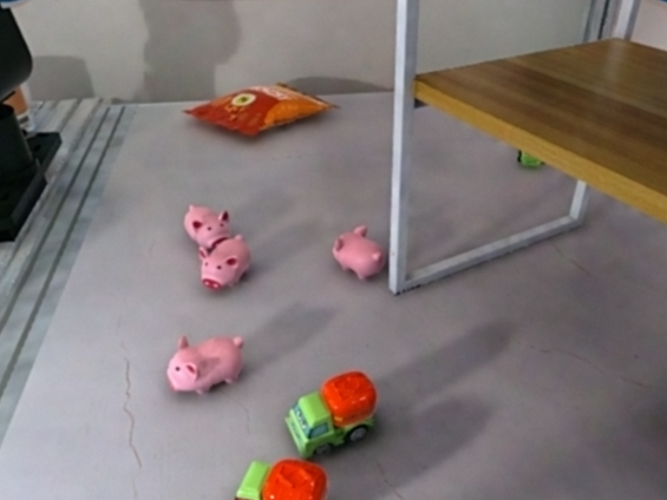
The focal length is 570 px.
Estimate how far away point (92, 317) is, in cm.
43.1
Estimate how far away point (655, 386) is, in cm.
37.9
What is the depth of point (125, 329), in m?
0.420
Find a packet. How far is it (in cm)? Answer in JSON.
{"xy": [255, 111], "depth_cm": 70.4}
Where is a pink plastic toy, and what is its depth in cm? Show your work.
Pixel: (359, 252)
Edge pixels: (345, 233), (372, 274)
Span in pixels = √((372 − 345)² + (274 − 233)²) = 49 px
Actual span ≈ 4.2 cm
Depth = focal length × actual span / span in pixels = 570 × 4.2 / 49 = 48.9 cm
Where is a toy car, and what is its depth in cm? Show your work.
Pixel: (327, 420)
Edge pixels: (291, 433), (376, 395)
Span in pixels = √((376 − 291)² + (433 − 395)²) = 93 px
Actual span ≈ 5.6 cm
Depth = focal length × actual span / span in pixels = 570 × 5.6 / 93 = 34.3 cm
